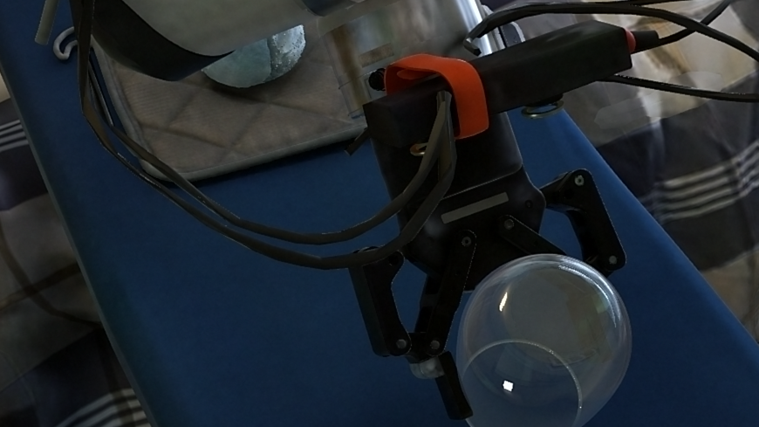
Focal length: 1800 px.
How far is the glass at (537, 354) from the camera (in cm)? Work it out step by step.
Actual span ≈ 9.0 cm
Edges: (456, 354), (630, 354)
Span in the image = 630 - 456 = 174 px
Distance = focal length * actual span / span in the image = 1800 * 9.0 / 174 = 93.1 cm
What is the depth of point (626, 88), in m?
1.630
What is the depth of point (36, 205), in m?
1.481
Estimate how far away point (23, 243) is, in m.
1.465
